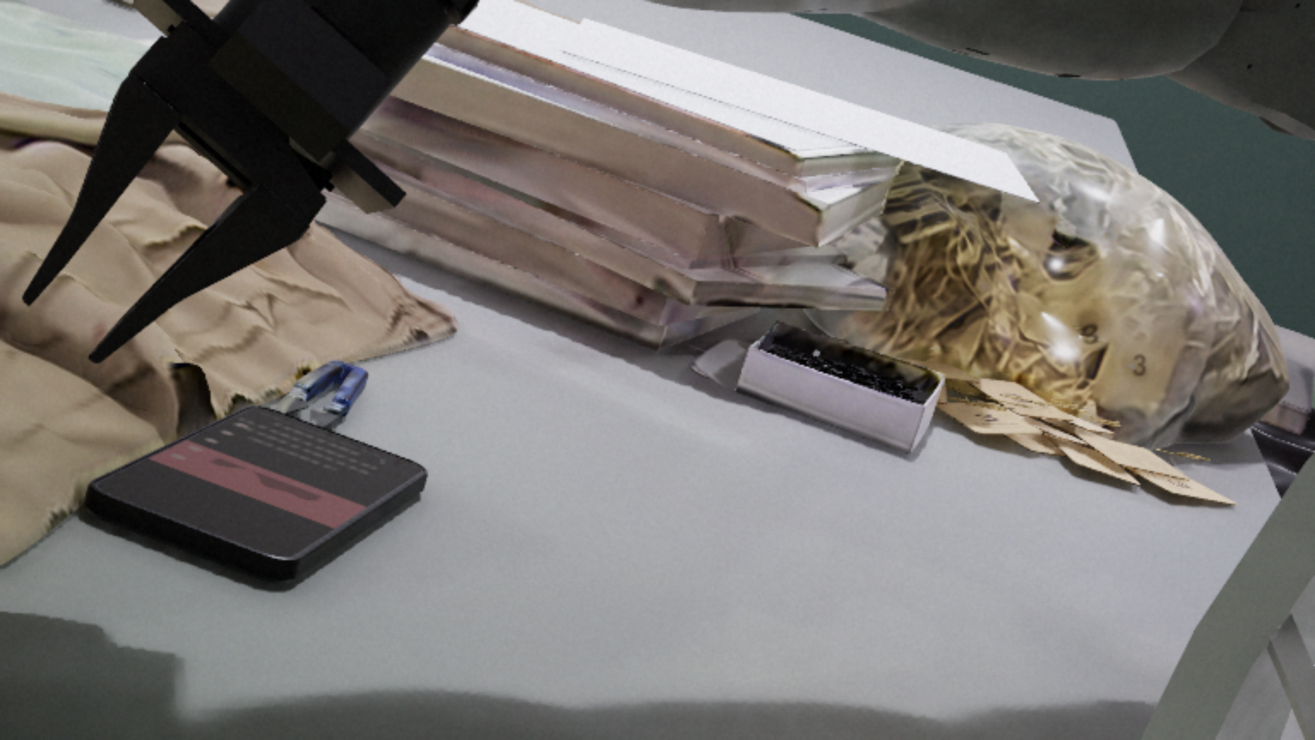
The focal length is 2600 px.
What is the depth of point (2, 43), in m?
1.629
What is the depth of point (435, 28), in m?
0.824
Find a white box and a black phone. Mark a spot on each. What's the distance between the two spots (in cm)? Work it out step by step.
White box: pixel (815, 396), depth ≈ 137.0 cm
Black phone: pixel (278, 526), depth ≈ 91.6 cm
Gap in the image plane ≈ 22.1 cm
Depth gap = 137.0 − 91.6 = 45.4 cm
Straight-line distance = √(gap in the image plane² + depth gap²) = √(22.1² + 45.4²) = 50.5 cm
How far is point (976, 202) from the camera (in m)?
1.643
